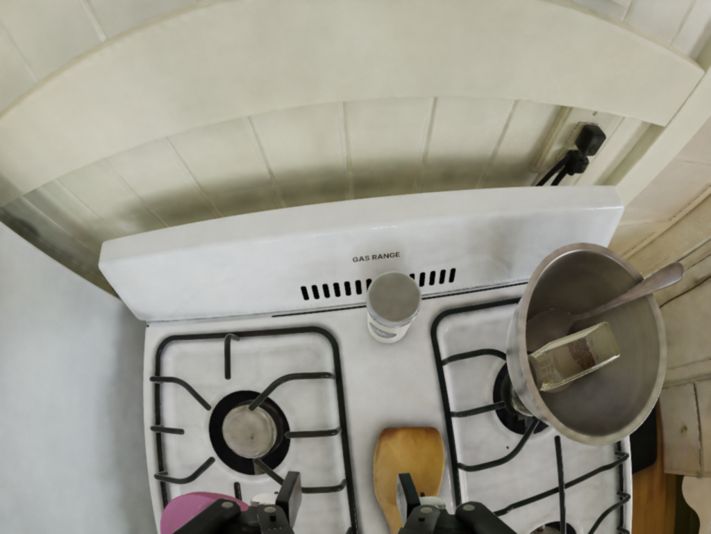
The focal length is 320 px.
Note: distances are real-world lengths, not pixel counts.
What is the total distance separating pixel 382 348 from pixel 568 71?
1.062 feet

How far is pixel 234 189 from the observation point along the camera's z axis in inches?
13.06

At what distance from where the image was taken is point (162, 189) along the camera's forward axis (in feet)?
1.002

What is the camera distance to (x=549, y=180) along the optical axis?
37.5cm

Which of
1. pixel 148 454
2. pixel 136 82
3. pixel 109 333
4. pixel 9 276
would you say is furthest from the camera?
pixel 109 333

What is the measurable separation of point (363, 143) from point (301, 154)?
62 mm

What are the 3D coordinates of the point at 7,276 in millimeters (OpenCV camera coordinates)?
(-358, 10, 185)

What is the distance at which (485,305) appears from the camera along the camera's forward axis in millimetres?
340

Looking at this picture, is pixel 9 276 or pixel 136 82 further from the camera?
pixel 9 276

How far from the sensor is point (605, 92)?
204 millimetres

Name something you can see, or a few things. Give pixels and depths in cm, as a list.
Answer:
- stove grate (478, 352): 29.4 cm
- spoon (558, 327): 27.4 cm
- rectangular glass jar (600, 344): 23.8 cm
- kitchen cabinet (678, 417): 82.4 cm

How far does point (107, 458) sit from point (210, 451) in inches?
6.64

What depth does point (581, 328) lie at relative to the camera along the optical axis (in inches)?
11.39

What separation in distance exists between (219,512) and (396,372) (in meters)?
0.241

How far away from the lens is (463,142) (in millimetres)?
304

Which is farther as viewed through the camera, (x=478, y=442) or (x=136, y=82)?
(x=478, y=442)

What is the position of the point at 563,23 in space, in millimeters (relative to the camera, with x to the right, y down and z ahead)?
(153, -179, 149)

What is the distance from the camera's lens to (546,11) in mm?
143
